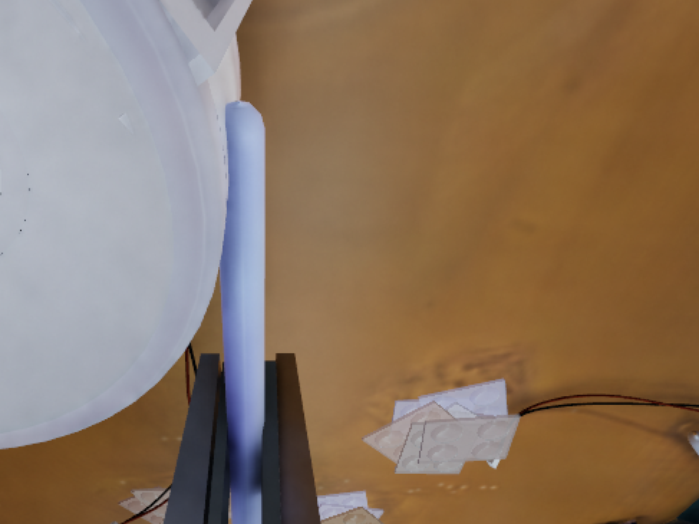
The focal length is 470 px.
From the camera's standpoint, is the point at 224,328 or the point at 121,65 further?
the point at 224,328

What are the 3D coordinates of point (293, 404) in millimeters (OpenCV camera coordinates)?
(-13, 27, 91)

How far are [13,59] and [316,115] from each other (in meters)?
0.092

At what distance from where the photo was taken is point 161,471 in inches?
8.89

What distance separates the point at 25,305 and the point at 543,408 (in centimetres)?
21.9

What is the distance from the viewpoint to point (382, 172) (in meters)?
0.145

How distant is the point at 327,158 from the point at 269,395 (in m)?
0.074

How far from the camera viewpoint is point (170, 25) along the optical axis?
3.8 centimetres

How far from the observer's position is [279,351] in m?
0.186

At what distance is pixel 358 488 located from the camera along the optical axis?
0.852ft

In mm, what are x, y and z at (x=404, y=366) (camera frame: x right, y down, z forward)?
(16, 42, 203)

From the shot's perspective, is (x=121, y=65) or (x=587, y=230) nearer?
(x=121, y=65)

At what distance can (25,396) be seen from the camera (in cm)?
6.6

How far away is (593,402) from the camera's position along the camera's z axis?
0.761 feet

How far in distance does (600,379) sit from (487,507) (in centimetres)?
11.0

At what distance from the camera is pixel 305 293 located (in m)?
0.170

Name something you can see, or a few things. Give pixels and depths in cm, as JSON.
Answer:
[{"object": "translucent plate", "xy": [484, 435], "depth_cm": 19.6}]
